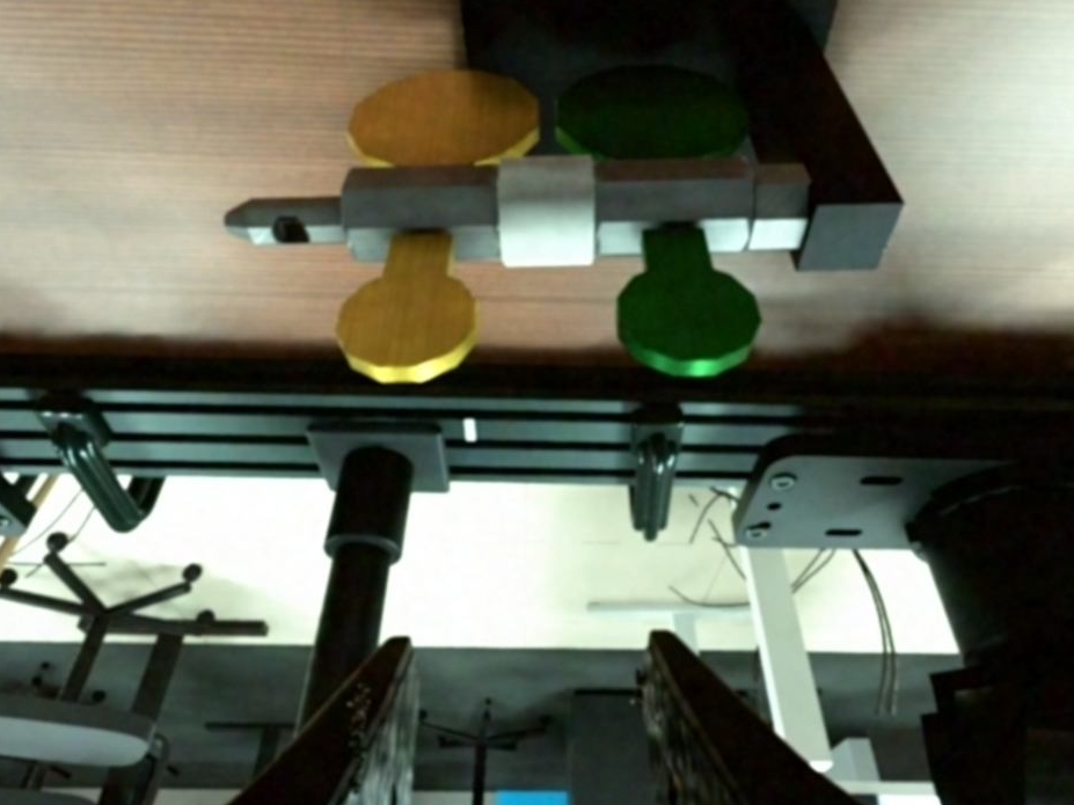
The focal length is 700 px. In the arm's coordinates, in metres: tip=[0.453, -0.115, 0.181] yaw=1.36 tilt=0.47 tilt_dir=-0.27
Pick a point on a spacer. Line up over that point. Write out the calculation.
Spacer: pixel (552, 187)
Where the gripper would land: (539, 112)
Offset right in the picture ≈ 0.002 m
Offset up in the picture ≈ 0.022 m, after correcting for the viewing angle (in raw pixels, the point is below the landing spot)
Picture right, in the arm's axes = (cos(yaw), sin(yaw)) = (cos(1.36), sin(1.36)) = (0.209, 0.978)
Picture up, in the arm's axes = (-sin(yaw), cos(yaw)) = (-0.978, 0.209)
Move = offset right × picture right + offset up × picture up = 0.002 × (0.209, 0.978) + 0.022 × (-0.978, 0.209) = (-0.021, 0.007) m
Goal = tip + move = (0.453, -0.115) + (-0.021, 0.007) = (0.432, -0.108) m
Length of the move = √((-0.021)² + 0.007²) = 0.022 m
Lined up before moving (within 0.02 m)? 0.022 ≥ 0.02, so no
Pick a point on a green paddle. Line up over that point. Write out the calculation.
Green paddle: pixel (664, 165)
Where the gripper would land: (539, 112)
Offset right in the picture ≈ 0.024 m
Offset up in the picture ≈ 0.023 m, after correcting for the viewing angle (in raw pixels, the point is below the landing spot)
Picture right, in the arm's axes = (cos(yaw), sin(yaw)) = (cos(1.36), sin(1.36)) = (0.209, 0.978)
Picture up, in the arm's axes = (-sin(yaw), cos(yaw)) = (-0.978, 0.209)
Move = offset right × picture right + offset up × picture up = 0.024 × (0.209, 0.978) + 0.023 × (-0.978, 0.209) = (-0.017, 0.028) m
Goal = tip + move = (0.453, -0.115) + (-0.017, 0.028) = (0.436, -0.087) m
Length of the move = √((-0.017)² + 0.028²) = 0.033 m
Lined up before moving (within 0.02 m)? 0.033 ≥ 0.02, so no
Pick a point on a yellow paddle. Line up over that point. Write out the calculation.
Yellow paddle: pixel (430, 213)
Where the gripper would land: (539, 112)
Offset right in the picture ≈ -0.020 m
Offset up in the picture ≈ 0.018 m, after correcting for the viewing angle (in raw pixels, the point is below the landing spot)
Picture right, in the arm's axes = (cos(yaw), sin(yaw)) = (cos(1.36), sin(1.36)) = (0.209, 0.978)
Picture up, in the arm's axes = (-sin(yaw), cos(yaw)) = (-0.978, 0.209)
Move = offset right × picture right + offset up × picture up = -0.020 × (0.209, 0.978) + 0.018 × (-0.978, 0.209) = (-0.022, -0.016) m
Goal = tip + move = (0.453, -0.115) + (-0.022, -0.016) = (0.431, -0.131) m
Length of the move = √((-0.022)² + (-0.016)²) = 0.027 m
Lined up before moving (within 0.02 m)? 0.027 ≥ 0.02, so no
